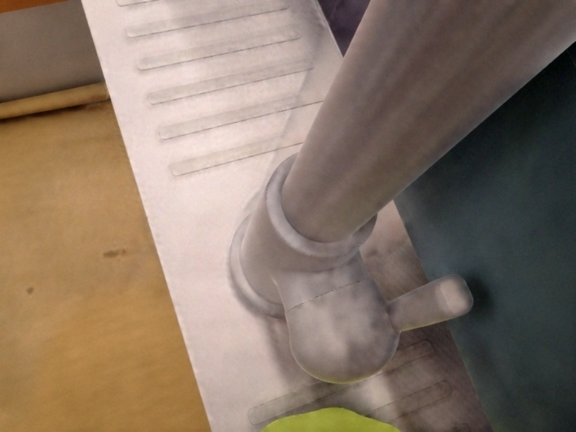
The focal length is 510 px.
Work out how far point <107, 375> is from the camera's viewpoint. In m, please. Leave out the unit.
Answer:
0.283
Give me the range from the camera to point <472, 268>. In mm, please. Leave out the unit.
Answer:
135
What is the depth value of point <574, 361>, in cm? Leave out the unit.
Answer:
10.1
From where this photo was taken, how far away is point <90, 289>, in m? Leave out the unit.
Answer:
0.297
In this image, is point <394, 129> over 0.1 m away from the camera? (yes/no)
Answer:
No.
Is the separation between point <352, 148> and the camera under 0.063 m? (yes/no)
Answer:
No.
